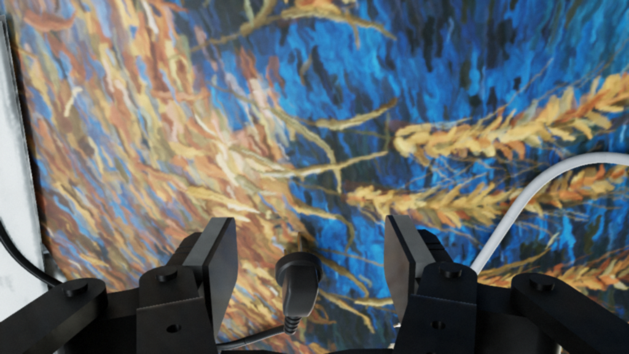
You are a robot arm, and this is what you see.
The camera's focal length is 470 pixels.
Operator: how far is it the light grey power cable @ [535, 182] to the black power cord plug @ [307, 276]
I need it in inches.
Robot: 6.3 inches
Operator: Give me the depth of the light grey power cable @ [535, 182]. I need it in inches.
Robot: 12.1 inches
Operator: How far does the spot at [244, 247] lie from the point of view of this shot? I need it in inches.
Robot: 13.3 inches
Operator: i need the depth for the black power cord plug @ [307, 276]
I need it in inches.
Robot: 11.9 inches
